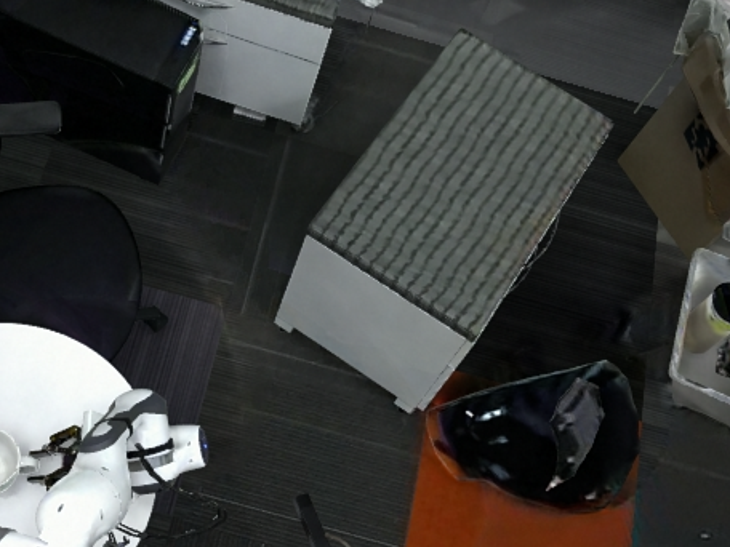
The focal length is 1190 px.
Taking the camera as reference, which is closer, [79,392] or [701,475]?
[79,392]

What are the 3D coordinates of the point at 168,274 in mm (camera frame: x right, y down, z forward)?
(-548, 2, 3310)

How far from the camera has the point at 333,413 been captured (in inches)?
127.58

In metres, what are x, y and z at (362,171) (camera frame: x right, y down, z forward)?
(-0.006, -0.246, 2.908)

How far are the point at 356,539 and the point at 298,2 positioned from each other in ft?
4.600

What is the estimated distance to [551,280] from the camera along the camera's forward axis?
3.595 meters

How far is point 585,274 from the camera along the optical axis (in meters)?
3.633

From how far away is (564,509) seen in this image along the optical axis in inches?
128.26

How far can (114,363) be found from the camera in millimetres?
3154

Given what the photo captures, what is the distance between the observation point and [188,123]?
3413mm

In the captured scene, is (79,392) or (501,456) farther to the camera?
(501,456)

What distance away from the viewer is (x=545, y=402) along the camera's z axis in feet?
10.891

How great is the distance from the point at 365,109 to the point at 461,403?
1.012 metres

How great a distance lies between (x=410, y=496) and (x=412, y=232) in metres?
0.765

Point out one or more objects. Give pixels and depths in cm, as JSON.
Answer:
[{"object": "computer", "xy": [128, 80], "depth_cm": 301.5}, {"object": "clear tub", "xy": [719, 367], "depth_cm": 336.0}, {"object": "black bag", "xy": [570, 467], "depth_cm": 314.1}, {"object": "pedestal", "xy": [409, 264], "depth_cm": 281.9}]

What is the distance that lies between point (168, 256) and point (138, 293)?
0.600 m

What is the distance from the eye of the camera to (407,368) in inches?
121.00

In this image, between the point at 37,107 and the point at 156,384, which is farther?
the point at 156,384
